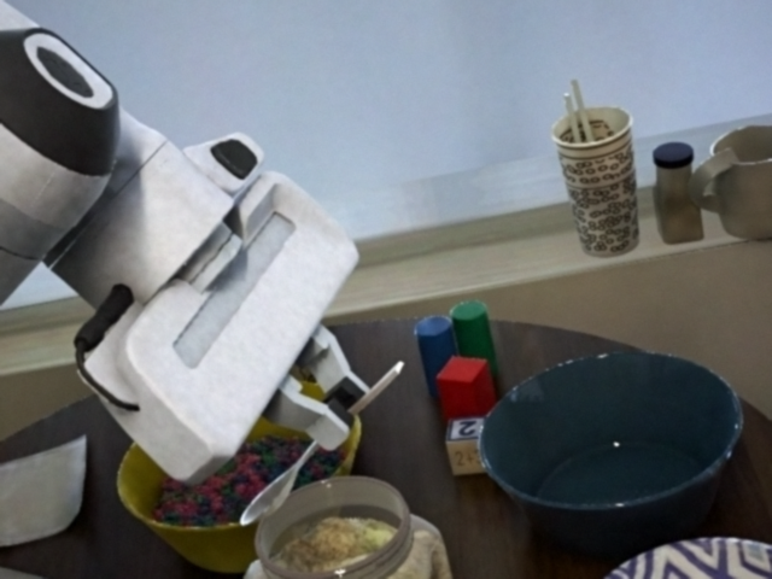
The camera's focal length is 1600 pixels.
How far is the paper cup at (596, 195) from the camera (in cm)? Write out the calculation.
Actual span ≈ 16.5 cm
Edges: (589, 107), (601, 257)
Span in pixels = √((601 - 589)² + (257 - 107)²) = 150 px
Distance from the camera = focal length × actual span / span in pixels = 1600 × 16.5 / 150 = 176.0 cm
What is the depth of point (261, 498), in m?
0.89
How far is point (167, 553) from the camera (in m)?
1.15
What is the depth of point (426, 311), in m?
1.78
